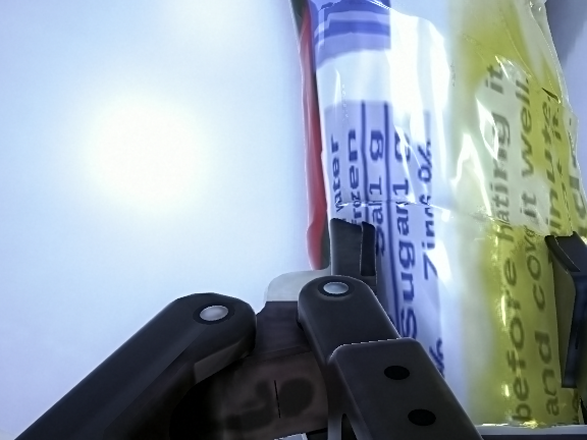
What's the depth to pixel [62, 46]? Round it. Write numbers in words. eight inches
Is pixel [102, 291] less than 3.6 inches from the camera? no
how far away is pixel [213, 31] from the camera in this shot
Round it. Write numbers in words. eight inches
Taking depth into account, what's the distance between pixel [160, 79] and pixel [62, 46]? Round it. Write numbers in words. one inch
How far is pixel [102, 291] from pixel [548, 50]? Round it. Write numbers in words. four inches
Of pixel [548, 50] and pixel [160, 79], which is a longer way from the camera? pixel [160, 79]
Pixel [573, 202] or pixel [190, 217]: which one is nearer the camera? pixel [573, 202]
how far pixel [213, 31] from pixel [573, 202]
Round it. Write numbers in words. four inches
